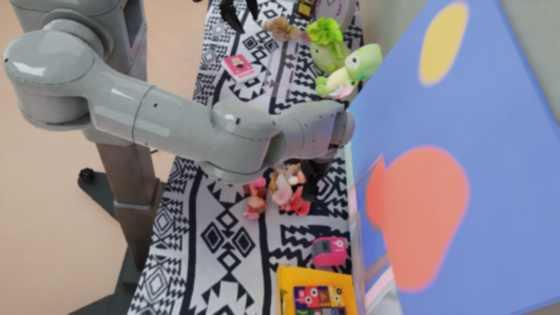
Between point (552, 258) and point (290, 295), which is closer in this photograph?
point (552, 258)

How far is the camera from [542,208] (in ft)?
1.970

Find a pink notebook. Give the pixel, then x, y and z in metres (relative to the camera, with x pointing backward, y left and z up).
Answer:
(236,64), at (-1.472, 0.151, 0.325)

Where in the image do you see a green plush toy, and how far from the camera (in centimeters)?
[346,82], 135.8 centimeters

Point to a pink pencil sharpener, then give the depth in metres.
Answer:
(325, 247), 1.036 metres

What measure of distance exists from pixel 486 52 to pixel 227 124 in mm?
524

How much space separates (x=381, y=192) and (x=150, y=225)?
0.715 m

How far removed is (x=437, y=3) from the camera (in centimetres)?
100.9

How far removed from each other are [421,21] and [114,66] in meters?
0.739

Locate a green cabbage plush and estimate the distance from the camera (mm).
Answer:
(326, 38), 1382 mm

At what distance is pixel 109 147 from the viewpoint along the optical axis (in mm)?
1019

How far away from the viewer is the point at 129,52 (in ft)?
2.548

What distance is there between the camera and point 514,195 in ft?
2.141

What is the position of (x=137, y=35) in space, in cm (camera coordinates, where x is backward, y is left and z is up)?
(-81.8, 27.5, 23.6)

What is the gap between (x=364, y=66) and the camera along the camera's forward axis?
1292 mm

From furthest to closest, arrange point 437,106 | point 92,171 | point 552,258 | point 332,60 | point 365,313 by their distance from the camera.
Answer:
point 92,171, point 332,60, point 365,313, point 437,106, point 552,258

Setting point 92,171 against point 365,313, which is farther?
point 92,171

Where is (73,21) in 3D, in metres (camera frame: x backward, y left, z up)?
(-0.657, 0.322, 0.212)

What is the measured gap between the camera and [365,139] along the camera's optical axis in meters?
1.188

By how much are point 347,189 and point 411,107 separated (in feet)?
1.060

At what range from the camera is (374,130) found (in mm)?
1151
